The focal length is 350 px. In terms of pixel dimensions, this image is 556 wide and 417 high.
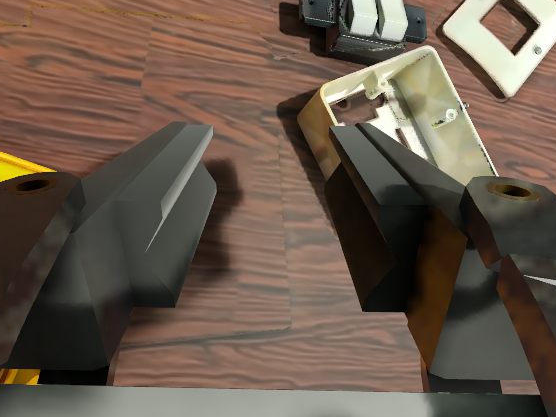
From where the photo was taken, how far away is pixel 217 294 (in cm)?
17.1

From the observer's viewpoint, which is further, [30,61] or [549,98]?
[549,98]

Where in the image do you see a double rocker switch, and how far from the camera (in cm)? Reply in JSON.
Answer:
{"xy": [361, 12], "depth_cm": 17.3}

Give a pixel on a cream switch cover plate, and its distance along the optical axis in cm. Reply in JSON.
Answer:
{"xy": [471, 33], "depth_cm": 21.6}

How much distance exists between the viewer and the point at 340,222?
88mm

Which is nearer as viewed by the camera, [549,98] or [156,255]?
[156,255]

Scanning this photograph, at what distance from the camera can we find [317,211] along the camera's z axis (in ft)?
0.618

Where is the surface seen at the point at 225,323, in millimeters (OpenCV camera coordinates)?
(-26, 56, 171)

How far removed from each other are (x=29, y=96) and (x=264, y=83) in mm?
114

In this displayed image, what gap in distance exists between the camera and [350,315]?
0.186 m

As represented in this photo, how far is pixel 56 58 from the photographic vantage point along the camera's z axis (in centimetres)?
16.6

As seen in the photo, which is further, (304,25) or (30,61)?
(304,25)

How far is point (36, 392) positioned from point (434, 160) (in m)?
0.214

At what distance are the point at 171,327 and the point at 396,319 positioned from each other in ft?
0.382

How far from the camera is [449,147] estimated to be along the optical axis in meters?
0.192

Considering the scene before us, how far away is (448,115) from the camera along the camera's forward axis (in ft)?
0.577

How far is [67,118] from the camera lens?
0.539ft

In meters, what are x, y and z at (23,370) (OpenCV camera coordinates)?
(-0.108, 0.069, 0.147)

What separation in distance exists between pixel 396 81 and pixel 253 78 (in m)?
0.083
